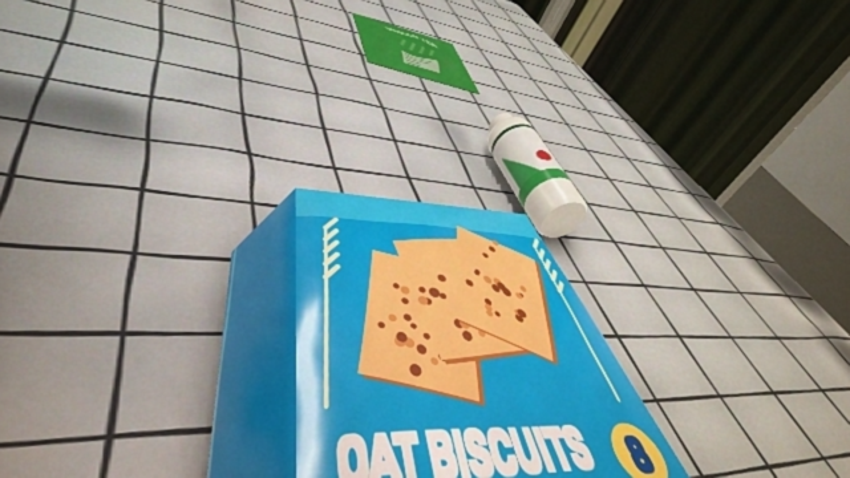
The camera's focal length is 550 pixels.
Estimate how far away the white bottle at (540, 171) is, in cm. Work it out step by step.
True size ≈ 3.2 cm
Opposite edges: (513, 191), (557, 161)
Apparent size = √((557 − 513)² + (191 − 161)²) = 53 px
Distance from the camera = focal length × true size ÷ apparent size = 550 × 3.2 ÷ 53 = 33.2 cm
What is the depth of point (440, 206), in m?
0.242
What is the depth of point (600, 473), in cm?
16.9
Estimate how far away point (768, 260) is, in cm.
44.2
